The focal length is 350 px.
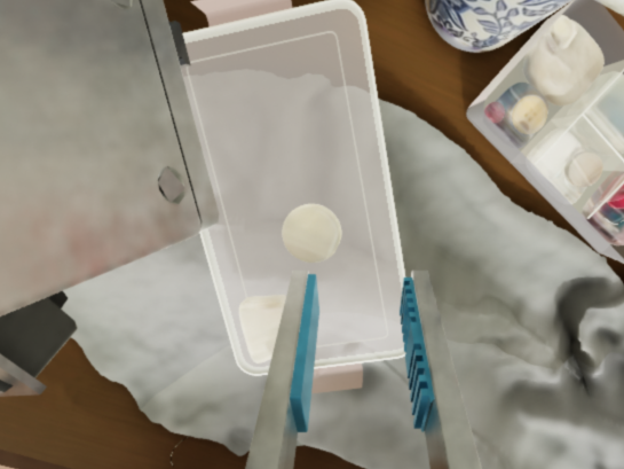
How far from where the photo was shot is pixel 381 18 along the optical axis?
0.744 feet

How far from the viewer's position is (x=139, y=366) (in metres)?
0.28

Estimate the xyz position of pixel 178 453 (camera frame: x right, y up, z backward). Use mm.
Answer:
(-108, -182, -308)

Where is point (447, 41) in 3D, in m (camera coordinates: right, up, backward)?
(0.091, 0.128, -0.221)

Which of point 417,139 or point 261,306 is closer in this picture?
point 261,306

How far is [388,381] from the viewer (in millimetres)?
237

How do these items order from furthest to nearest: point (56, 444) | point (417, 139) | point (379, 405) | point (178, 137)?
point (56, 444) > point (379, 405) > point (417, 139) > point (178, 137)

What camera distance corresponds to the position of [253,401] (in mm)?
290

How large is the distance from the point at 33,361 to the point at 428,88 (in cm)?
24.3

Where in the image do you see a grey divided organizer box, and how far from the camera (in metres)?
[614,171], 0.218 metres

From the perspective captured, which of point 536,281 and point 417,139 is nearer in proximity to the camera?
point 417,139

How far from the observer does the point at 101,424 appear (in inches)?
12.02

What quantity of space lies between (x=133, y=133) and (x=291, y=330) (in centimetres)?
7.6

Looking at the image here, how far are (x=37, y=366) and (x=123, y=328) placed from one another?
201mm

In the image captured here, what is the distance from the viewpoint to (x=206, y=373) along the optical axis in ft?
0.94

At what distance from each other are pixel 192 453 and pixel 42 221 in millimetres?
334

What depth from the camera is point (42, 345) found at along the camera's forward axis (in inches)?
3.75

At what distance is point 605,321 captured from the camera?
225mm
